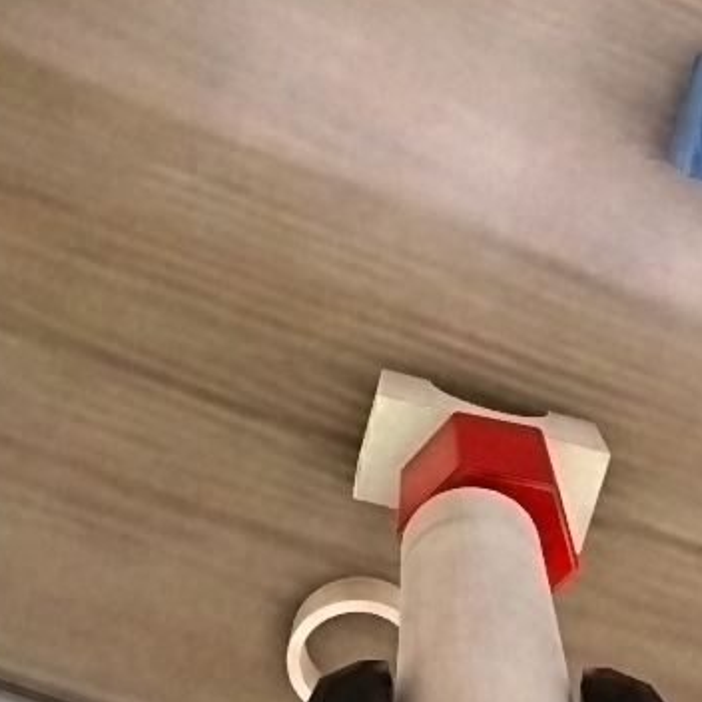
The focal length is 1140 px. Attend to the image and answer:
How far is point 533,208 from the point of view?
300 mm

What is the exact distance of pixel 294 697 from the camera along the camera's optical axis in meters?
0.341

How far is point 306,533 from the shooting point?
0.327 metres

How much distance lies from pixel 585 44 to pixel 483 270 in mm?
63

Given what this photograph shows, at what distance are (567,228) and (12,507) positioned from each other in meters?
0.174

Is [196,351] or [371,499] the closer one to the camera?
[371,499]

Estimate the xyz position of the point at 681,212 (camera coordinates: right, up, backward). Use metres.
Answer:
(0.087, 0.036, -0.298)

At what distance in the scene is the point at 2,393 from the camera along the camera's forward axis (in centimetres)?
32.1

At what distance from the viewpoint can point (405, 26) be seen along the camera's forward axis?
0.290 metres

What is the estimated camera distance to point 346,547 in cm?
32.7

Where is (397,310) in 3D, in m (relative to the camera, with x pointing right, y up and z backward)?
(0.013, 0.011, -0.309)

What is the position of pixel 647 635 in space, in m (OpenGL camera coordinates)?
(0.087, -0.084, -0.330)

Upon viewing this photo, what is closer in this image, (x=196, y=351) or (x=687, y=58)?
(x=687, y=58)

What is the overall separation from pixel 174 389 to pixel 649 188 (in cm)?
13.9

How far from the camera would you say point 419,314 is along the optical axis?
0.309 metres

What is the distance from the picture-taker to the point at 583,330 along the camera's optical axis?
1.008 feet

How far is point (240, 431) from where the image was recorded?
320 mm

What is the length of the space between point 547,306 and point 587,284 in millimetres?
12

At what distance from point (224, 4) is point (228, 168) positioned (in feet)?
0.132

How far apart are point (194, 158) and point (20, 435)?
9.2cm
